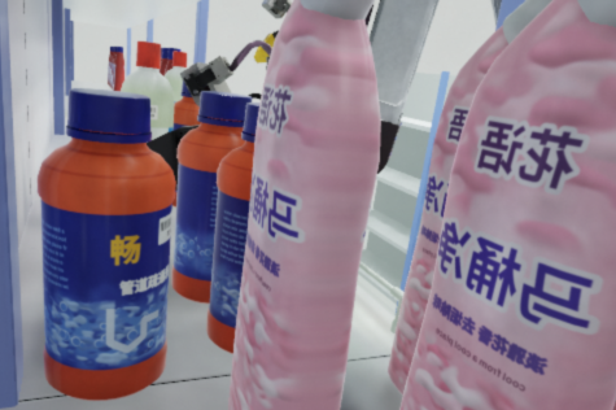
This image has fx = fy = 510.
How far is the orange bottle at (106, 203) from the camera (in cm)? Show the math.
Physical span: about 16.8 cm
Endpoints: (106, 89), (106, 400)
Span in pixels = 400 - 89 = 311 px
Depth = focal length * physical span / span in pixels = 510 * 16.8 / 311 = 27.5 cm
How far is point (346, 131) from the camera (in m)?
0.195
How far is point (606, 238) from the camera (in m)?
0.148
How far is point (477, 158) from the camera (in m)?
0.183
